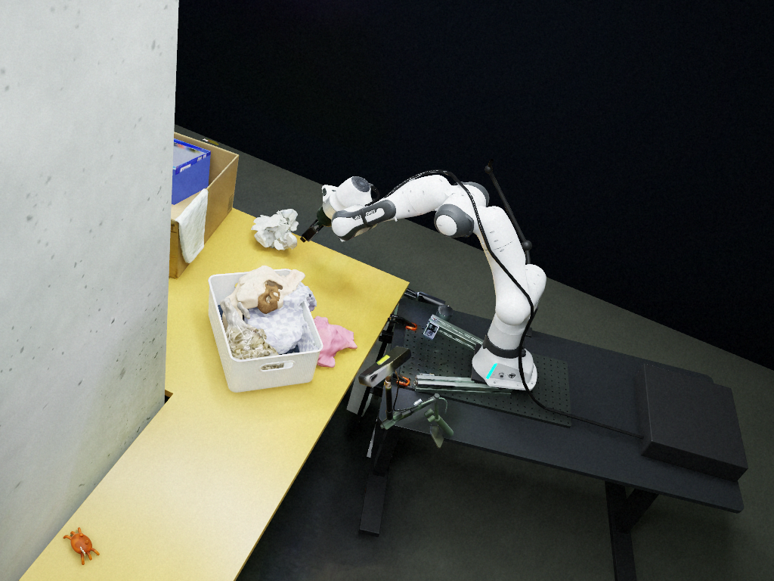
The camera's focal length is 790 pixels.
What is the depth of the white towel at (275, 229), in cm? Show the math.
Real size ≈ 13.5 cm
Edge pixels: (273, 214), (278, 249)
Size in the image = √((278 - 273)² + (249 - 214)²) = 35 px
Depth = focal length · real size / size in the image = 790 · 13.5 / 35 = 304.7 cm
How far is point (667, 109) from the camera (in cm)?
364.7
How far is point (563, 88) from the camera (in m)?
3.767
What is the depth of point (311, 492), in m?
3.100
